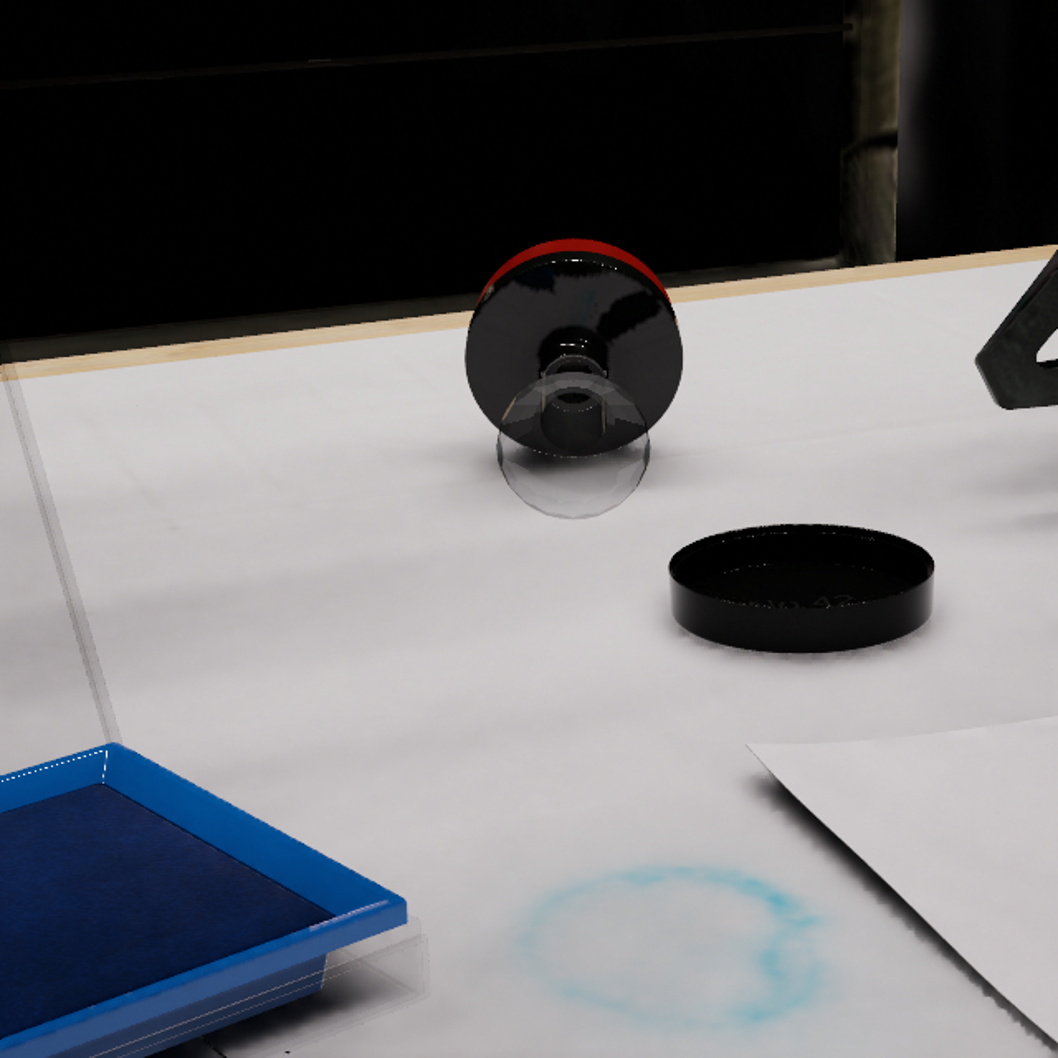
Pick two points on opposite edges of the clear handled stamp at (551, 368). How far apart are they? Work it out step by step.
Actual span ≈ 5.1 cm
Opposite edges: (466, 335), (664, 413)
Span in the image = √((664 − 466)² + (413 − 335)²) = 213 px
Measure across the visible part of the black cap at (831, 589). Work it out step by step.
Actual span ≈ 5.2 cm
Opposite edges: (669, 589), (934, 589)
Span in the image = 934 − 669 = 265 px
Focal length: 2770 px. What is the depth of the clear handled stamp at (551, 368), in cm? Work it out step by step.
Depth = focal length × actual span / span in the image = 2770 × 5.1 / 213 = 66.3 cm
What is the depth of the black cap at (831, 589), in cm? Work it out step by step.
Depth = focal length × actual span / span in the image = 2770 × 5.2 / 265 = 54.4 cm
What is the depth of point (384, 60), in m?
2.14
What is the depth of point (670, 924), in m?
0.43
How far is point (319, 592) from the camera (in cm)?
58.3
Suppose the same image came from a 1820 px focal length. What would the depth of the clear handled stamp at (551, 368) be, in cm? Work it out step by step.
Depth = focal length × actual span / span in the image = 1820 × 5.1 / 213 = 43.6 cm
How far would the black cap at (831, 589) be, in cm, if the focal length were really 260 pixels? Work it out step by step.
Depth = focal length × actual span / span in the image = 260 × 5.2 / 265 = 5.1 cm
